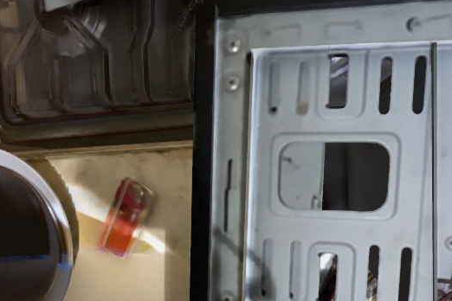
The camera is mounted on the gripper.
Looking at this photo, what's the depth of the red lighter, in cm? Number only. 32.1
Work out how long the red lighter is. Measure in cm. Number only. 7.7
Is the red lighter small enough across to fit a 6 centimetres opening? yes
